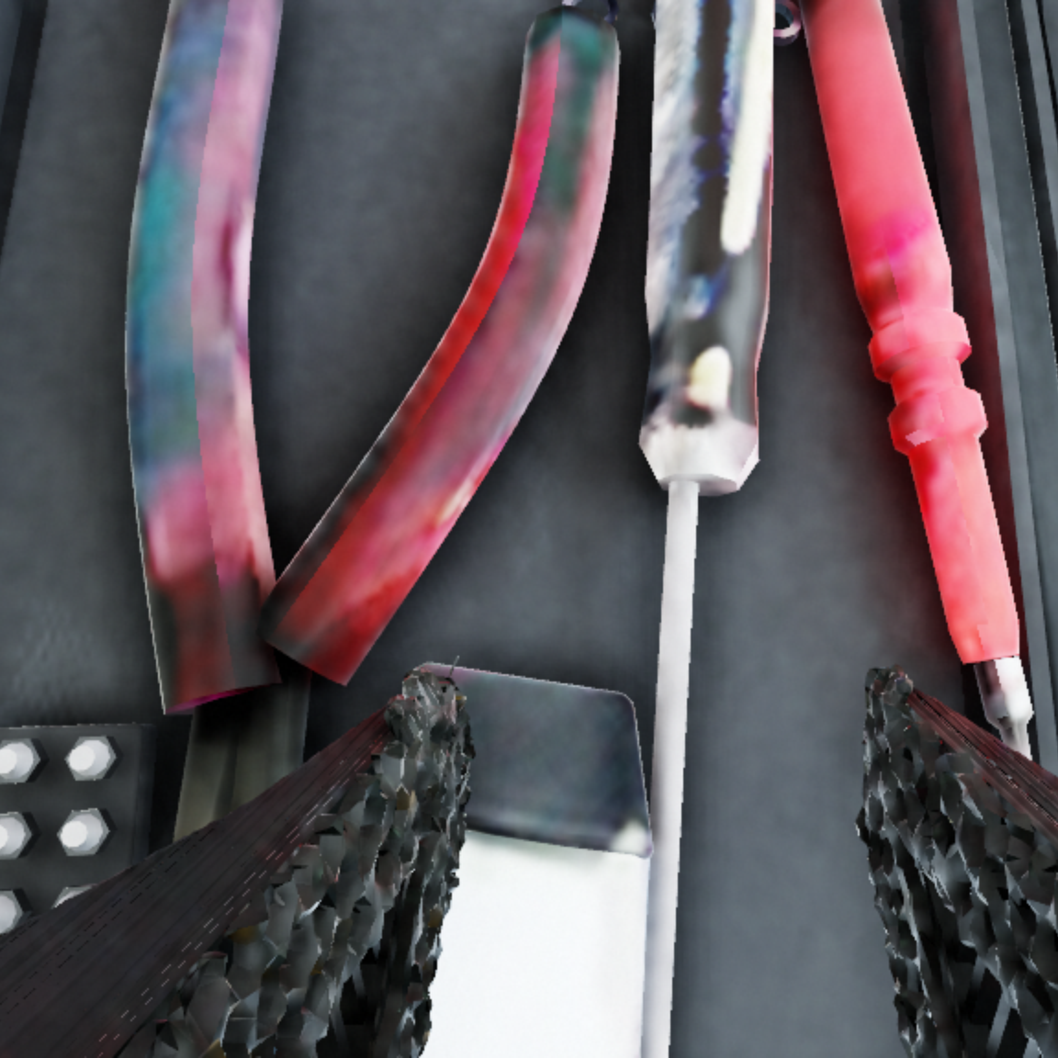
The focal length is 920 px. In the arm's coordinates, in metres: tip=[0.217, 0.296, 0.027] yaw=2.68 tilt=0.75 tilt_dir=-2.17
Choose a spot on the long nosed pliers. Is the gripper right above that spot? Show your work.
Long nosed pliers: pixel (215, 585)
Going straight down, the gripper lands at: (637, 728)
Gap right in the picture ≈ -0.056 m
Gap up in the picture ≈ 0.019 m
Picture right, in the arm's axes = (cos(yaw), sin(yaw)) = (cos(2.68), sin(2.68)) = (-0.895, 0.445)
Picture up, in the arm's axes = (-sin(yaw), cos(yaw)) = (-0.445, -0.895)
Move = gap right × picture right + gap up × picture up = -0.056 × (-0.895, 0.445) + 0.019 × (-0.445, -0.895) = (0.042, -0.042) m
New position = tip + move = (0.217, 0.296) + (0.042, -0.042) = (0.259, 0.254) m
Length of the move = √(0.042² + (-0.042)²) = 0.059 m
Lined up (within 0.02 m)? 0.059 ≥ 0.02, so no
